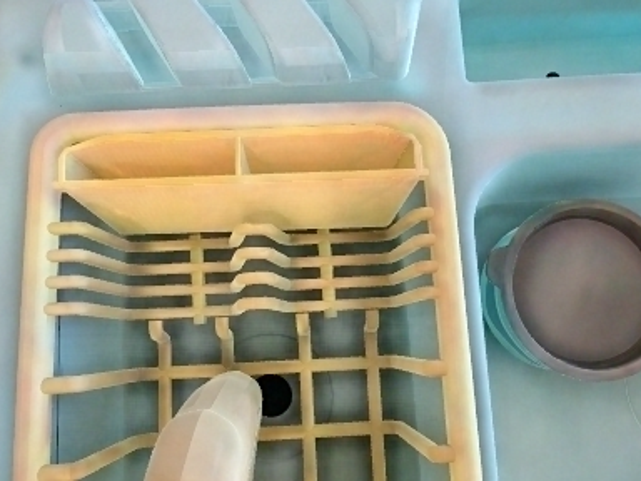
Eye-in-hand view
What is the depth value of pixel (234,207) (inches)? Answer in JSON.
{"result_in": 7.4}
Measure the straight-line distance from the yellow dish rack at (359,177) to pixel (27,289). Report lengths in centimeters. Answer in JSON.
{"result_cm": 10.4}
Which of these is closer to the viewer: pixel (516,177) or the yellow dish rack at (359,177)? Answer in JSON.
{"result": "yellow dish rack at (359,177)"}
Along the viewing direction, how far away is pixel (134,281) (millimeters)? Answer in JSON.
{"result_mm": 225}
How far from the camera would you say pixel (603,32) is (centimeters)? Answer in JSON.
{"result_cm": 21.9}
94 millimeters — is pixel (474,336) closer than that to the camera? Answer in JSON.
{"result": false}
